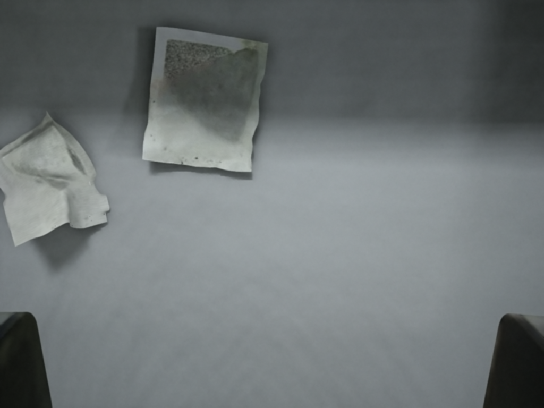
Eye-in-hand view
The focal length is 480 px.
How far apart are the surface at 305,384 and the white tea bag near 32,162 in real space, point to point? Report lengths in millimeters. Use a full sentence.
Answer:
Taking depth into account, the surface at 305,384 and the white tea bag near 32,162 are 230 millimeters apart.
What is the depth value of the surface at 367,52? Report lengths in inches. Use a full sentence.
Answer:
The surface at 367,52 appears at a camera distance of 10.9 inches.
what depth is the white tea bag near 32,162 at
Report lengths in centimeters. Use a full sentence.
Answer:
The white tea bag near 32,162 is at a depth of 28.3 centimeters.
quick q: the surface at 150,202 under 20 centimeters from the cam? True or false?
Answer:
false
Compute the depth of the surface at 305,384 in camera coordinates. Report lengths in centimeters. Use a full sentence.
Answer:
Relative to the camera, the surface at 305,384 sits at a depth of 33.3 centimeters.
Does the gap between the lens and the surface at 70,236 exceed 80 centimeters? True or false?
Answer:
false
